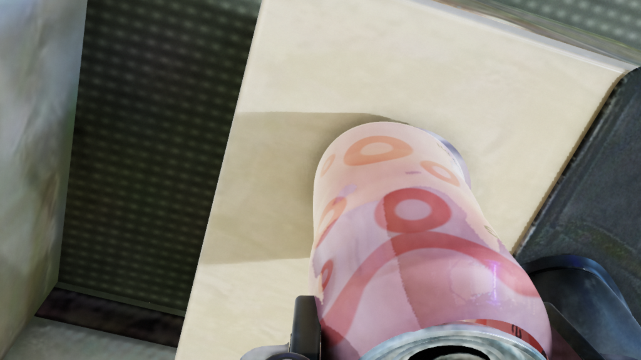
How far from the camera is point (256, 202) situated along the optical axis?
0.789 feet

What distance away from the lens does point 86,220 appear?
1136 millimetres

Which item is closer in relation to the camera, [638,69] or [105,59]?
[638,69]

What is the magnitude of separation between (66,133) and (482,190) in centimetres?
94.3

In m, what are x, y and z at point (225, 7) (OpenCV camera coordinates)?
(-0.162, -0.296, 0.939)

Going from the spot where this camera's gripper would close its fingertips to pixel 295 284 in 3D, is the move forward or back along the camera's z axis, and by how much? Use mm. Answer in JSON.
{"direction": "forward", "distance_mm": 92}

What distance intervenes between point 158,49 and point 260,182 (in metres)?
0.82

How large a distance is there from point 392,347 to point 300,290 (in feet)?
0.47

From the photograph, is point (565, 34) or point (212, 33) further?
point (212, 33)

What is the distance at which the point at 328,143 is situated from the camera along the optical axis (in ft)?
0.75

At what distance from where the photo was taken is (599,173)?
0.23 meters

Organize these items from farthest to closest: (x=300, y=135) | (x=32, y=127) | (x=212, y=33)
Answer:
(x=212, y=33) → (x=32, y=127) → (x=300, y=135)

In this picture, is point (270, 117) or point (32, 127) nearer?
point (270, 117)

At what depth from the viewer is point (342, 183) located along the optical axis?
6.95 inches

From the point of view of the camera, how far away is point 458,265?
0.423 ft

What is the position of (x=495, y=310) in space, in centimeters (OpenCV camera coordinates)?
(3.9, 2.9, 12.4)

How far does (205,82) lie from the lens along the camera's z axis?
100.0 cm

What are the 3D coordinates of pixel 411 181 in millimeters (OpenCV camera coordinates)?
(27, 0, 161)

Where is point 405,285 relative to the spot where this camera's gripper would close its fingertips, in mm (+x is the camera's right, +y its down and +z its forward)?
(-10, -18, -40)

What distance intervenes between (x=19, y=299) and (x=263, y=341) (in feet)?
2.96

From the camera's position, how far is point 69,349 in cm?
106.2

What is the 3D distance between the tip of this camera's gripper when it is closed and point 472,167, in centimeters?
8.8

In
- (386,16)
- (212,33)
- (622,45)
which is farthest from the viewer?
(212,33)

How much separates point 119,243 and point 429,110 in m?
1.06

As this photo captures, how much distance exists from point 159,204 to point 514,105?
0.99 m

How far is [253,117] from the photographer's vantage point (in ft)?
0.73

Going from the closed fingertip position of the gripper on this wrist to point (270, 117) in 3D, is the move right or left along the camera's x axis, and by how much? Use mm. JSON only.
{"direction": "left", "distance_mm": 50}
